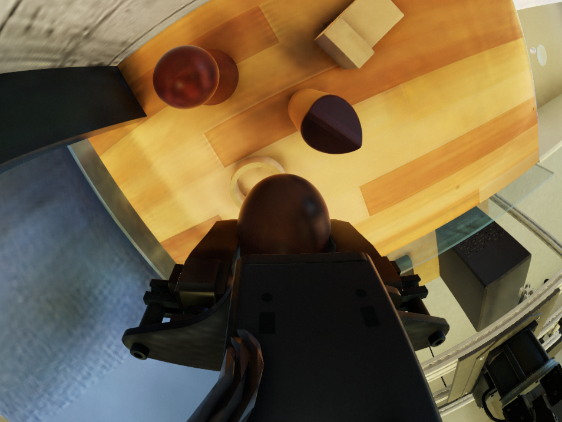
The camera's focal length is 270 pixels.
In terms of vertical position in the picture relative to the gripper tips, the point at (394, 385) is further down.
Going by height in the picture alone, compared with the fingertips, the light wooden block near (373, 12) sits higher.
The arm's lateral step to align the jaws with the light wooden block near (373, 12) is 2.3 inches right.
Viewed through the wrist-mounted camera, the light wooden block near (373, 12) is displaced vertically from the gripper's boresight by 4.6 inches up.
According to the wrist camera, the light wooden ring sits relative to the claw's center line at 0.4 inches up.
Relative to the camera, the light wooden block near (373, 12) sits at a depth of 5.0 inches.
